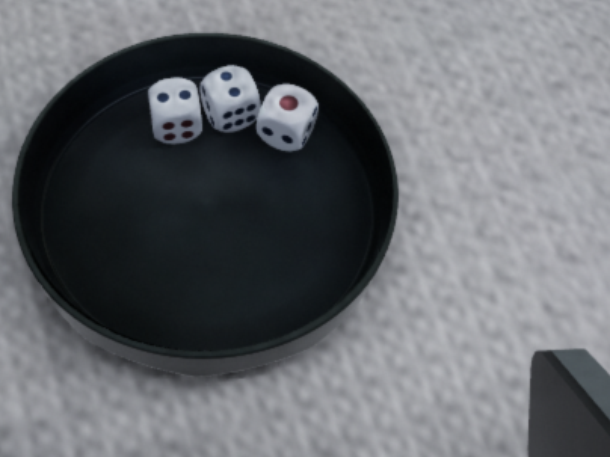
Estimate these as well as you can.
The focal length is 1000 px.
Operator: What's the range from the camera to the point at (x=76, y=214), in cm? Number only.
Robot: 21.7
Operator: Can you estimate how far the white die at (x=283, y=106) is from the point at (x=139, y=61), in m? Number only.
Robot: 0.037
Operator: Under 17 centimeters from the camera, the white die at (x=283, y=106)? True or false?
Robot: false
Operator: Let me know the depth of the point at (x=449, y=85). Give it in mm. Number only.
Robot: 253
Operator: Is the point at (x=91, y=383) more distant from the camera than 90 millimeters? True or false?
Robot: true
